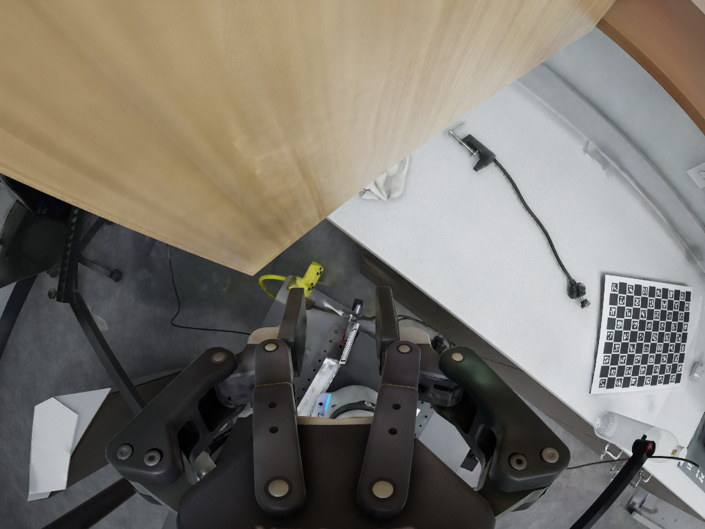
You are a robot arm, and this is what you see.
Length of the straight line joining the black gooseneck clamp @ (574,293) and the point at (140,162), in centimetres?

86.1

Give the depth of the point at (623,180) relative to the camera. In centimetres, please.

79.2

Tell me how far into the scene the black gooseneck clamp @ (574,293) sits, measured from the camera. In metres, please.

0.722

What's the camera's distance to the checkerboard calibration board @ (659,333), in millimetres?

720

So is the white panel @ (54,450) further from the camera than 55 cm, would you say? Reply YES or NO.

YES

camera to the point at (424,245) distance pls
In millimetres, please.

763

